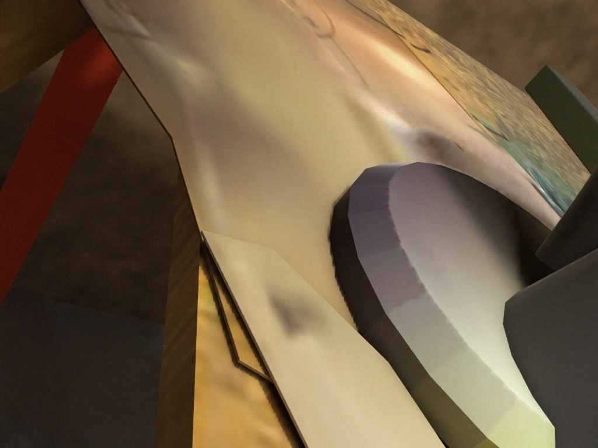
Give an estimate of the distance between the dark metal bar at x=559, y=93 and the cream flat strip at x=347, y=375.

It comes to 505 mm.

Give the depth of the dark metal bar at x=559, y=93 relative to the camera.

Depth: 571 mm.

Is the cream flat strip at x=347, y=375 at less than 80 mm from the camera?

no

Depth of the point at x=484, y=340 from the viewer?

I'd estimate 160 mm.

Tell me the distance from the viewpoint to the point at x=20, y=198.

Roughly 576 mm from the viewpoint.

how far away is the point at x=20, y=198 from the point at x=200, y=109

About 435 mm.

